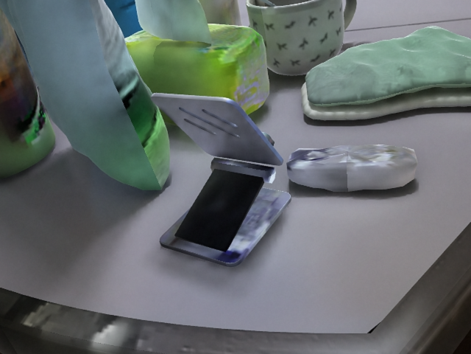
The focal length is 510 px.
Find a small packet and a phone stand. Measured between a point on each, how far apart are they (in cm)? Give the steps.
Small packet: at (345, 174), depth ~ 29.7 cm
Phone stand: at (227, 222), depth ~ 28.2 cm
Gap in the image plane ~ 7.4 cm
Depth gap = 29.7 - 28.2 = 1.5 cm
Distance = sqrt(gap in the image plane**2 + depth gap**2) = sqrt(7.4**2 + 1.5**2) = 7.6 cm
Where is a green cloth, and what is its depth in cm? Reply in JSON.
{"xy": [370, 93], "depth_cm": 36.4}
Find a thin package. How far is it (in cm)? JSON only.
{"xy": [121, 137], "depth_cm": 31.4}
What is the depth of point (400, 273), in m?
0.241
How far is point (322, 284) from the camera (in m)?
0.245
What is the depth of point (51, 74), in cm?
29.9
